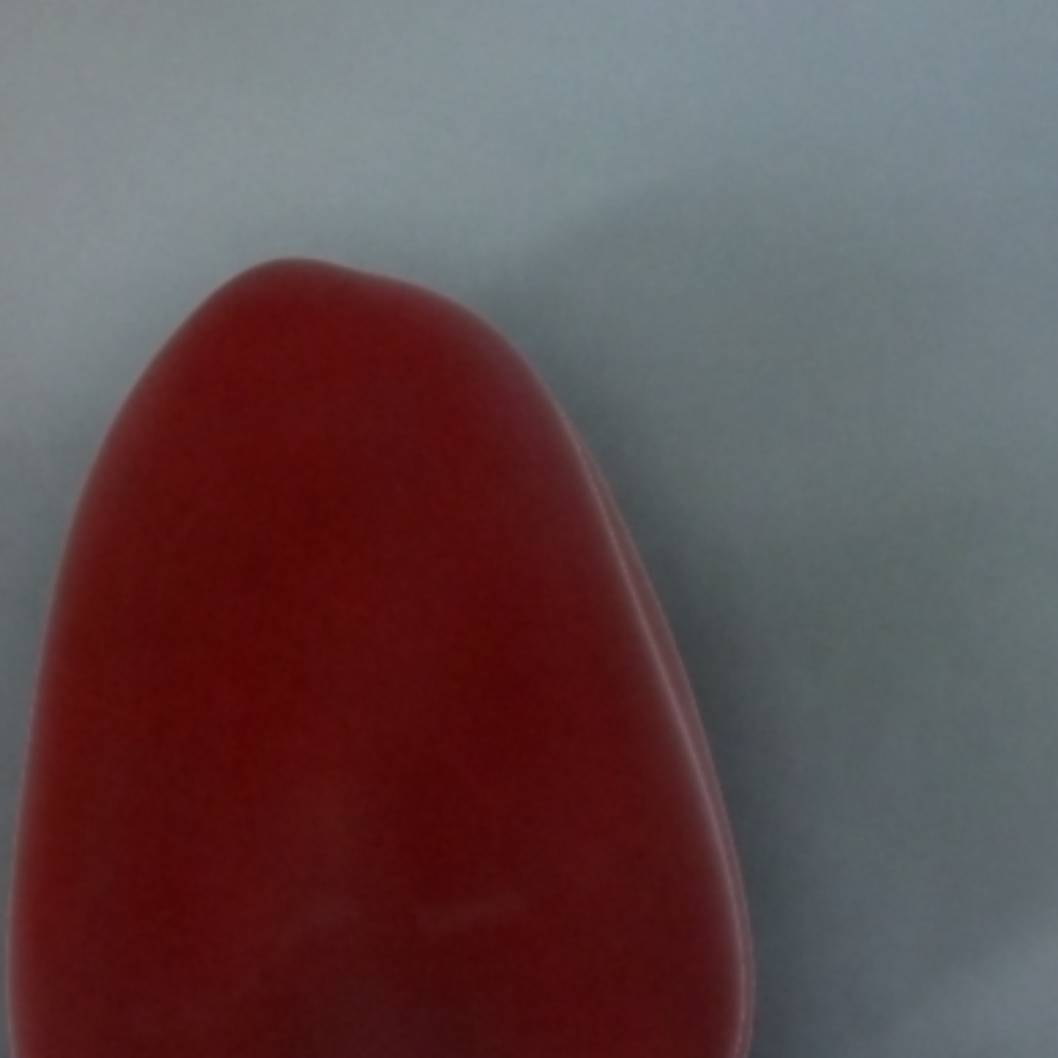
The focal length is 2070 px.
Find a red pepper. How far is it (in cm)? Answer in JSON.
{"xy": [312, 914], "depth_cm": 14.7}
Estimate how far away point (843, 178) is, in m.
0.208
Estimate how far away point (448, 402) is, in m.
0.167
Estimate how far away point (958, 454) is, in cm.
20.1
